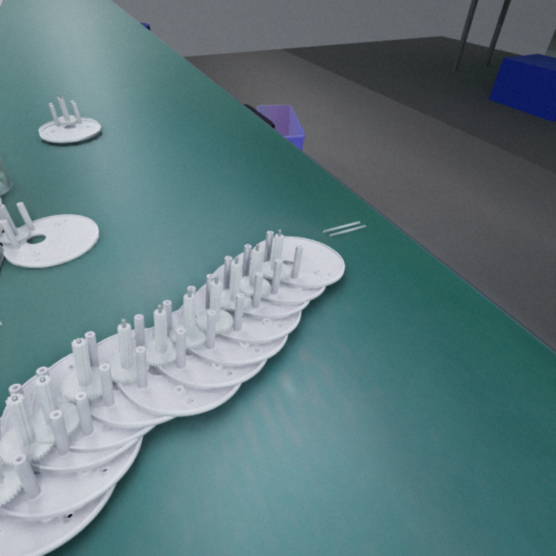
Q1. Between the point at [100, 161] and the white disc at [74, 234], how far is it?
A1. approx. 138 mm

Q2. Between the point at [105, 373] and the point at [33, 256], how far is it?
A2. approx. 160 mm

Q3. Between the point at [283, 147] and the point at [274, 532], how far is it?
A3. approx. 380 mm

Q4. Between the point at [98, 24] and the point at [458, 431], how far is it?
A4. approx. 1264 mm

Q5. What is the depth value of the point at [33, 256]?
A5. approx. 277 mm

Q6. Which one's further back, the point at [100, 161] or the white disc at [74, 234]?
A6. the point at [100, 161]

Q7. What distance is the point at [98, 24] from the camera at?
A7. approx. 1031 mm

